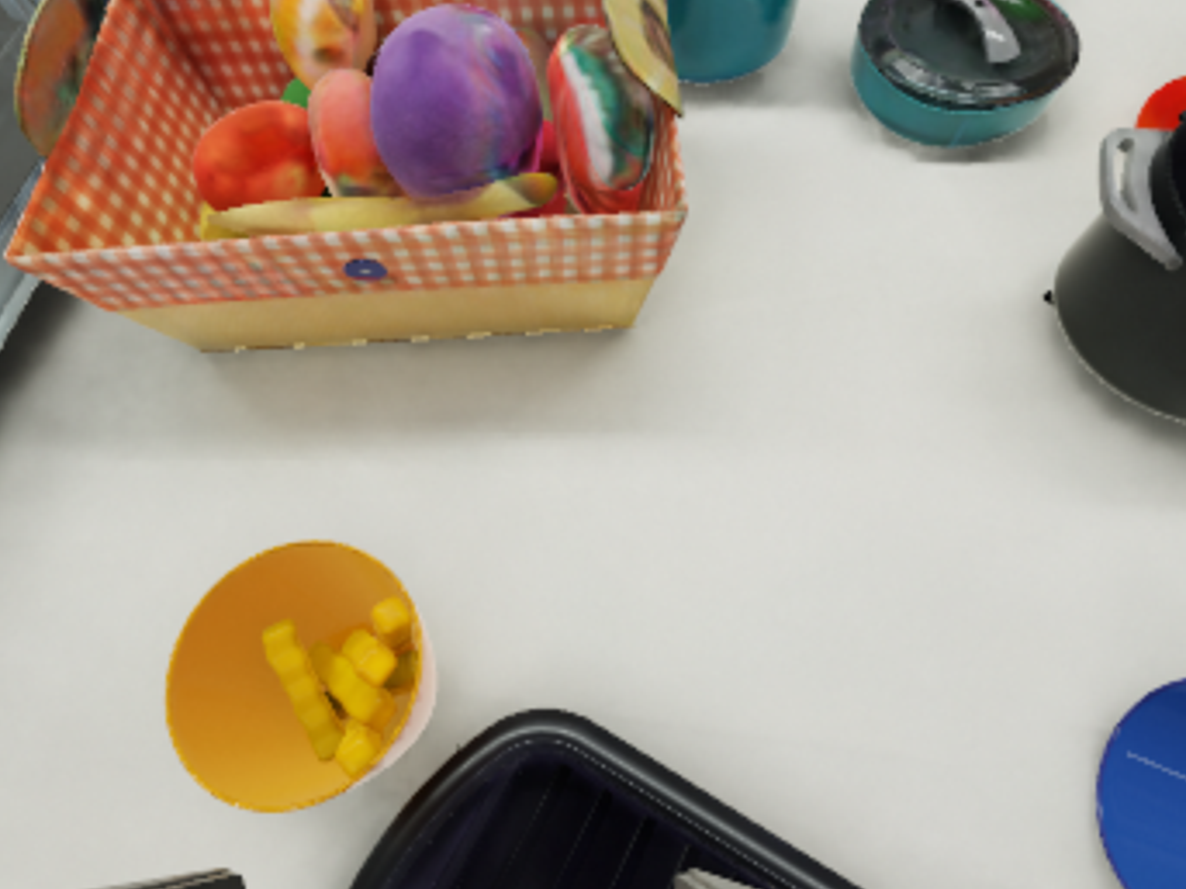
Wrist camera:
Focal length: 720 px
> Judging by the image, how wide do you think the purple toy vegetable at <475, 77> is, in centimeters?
around 7.1 centimeters
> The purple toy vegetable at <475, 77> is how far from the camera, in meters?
around 0.280 meters
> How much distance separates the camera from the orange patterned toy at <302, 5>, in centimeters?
around 31.7 centimeters
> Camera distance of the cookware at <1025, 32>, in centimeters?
around 39.0 centimeters
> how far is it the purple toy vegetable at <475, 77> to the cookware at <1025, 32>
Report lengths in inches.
around 12.4 inches
